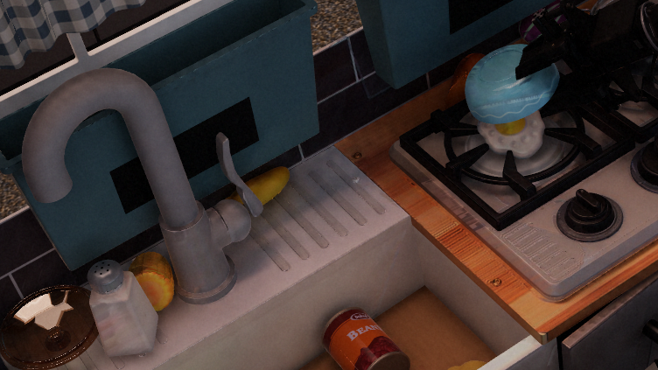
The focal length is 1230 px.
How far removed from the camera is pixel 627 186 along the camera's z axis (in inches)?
36.56

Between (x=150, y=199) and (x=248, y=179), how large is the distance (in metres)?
0.116

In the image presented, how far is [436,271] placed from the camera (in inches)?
38.70

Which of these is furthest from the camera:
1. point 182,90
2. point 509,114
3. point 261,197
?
point 261,197

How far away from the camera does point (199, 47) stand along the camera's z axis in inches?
35.98

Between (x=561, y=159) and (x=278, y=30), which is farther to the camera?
(x=561, y=159)

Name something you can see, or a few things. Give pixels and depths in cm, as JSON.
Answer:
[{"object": "light blue dish", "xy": [524, 97], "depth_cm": 92.1}, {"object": "brown clear plate", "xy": [47, 312], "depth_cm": 94.3}, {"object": "white shaker bottle", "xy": [131, 332], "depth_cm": 89.7}, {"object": "tap spout", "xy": [91, 84], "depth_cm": 79.0}, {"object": "can", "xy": [341, 336], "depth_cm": 95.2}]

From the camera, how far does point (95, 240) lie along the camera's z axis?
3.004 ft

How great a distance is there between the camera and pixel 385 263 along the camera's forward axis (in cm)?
98.2

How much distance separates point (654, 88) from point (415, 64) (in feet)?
0.630

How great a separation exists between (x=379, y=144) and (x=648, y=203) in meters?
0.236

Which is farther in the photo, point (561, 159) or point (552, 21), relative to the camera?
point (561, 159)

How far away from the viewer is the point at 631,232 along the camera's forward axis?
894 mm

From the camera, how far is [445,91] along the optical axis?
3.505 feet

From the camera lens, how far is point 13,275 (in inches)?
36.76

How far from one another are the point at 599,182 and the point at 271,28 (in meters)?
0.278

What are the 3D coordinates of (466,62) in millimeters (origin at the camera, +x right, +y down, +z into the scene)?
(117, -104, 1045)

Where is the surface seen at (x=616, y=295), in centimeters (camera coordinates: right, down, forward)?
(20.7, 7.9, 88.2)
